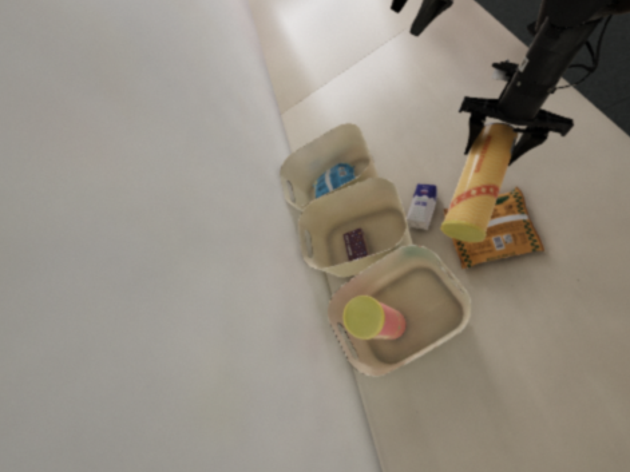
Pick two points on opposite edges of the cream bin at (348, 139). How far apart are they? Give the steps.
Real span ≈ 25.4 cm
Edge pixels: (282, 184), (368, 147)
Apparent span = √((368 − 282)² + (184 − 147)²) = 94 px
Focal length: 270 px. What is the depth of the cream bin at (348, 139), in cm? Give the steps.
Depth = focal length × real span ÷ apparent span = 270 × 25.4 ÷ 94 = 73.0 cm
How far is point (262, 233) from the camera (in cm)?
52.2
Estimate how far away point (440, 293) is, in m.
0.589
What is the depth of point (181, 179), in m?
0.380
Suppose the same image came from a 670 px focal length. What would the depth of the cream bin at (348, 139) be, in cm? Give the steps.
Depth = focal length × real span ÷ apparent span = 670 × 25.4 ÷ 94 = 181.0 cm
